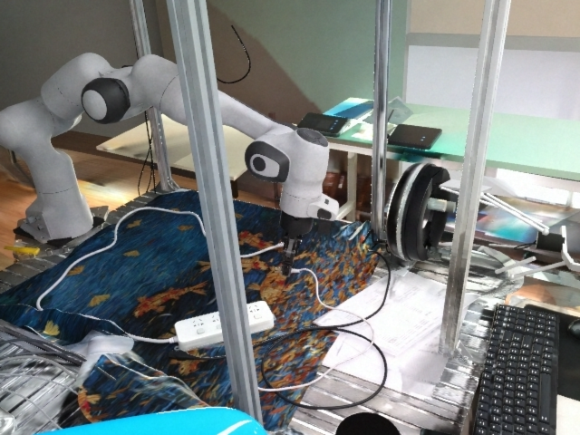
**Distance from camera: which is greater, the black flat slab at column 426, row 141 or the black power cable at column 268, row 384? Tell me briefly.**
Farther: the black flat slab

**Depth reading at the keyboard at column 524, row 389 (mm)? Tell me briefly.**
About 949 millimetres.

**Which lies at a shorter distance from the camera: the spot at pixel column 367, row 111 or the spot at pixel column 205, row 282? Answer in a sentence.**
I'd say the spot at pixel column 205, row 282.

